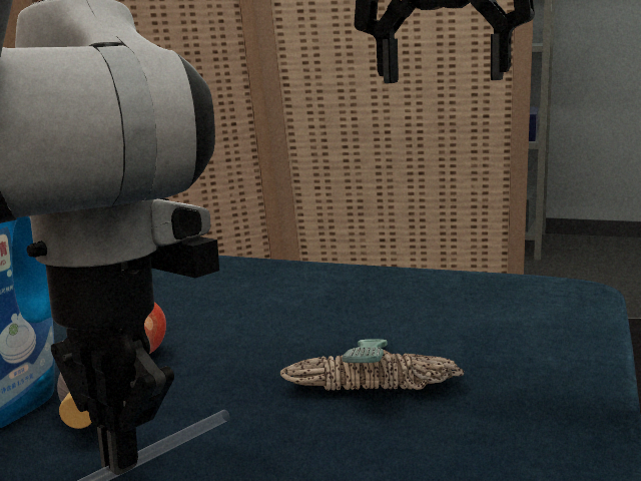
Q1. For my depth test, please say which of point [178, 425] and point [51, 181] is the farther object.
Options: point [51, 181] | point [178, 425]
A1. point [178, 425]

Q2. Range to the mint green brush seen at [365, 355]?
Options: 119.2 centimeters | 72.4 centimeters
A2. 72.4 centimeters

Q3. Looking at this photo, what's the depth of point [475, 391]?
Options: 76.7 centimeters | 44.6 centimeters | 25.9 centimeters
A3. 76.7 centimeters

